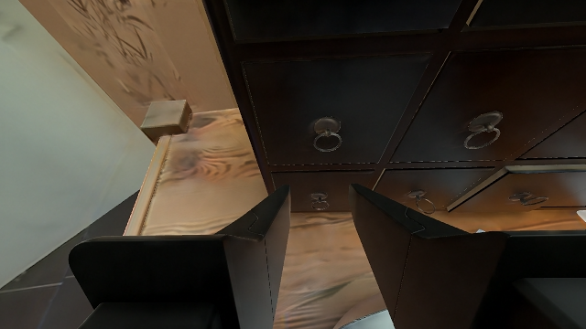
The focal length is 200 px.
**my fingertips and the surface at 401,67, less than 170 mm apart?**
yes

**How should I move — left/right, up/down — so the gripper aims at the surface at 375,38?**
right 22 mm and up 73 mm

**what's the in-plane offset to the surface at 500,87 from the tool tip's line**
right 94 mm and up 53 mm

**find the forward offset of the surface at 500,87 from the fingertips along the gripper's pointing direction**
21 mm

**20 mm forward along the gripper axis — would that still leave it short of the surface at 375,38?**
no

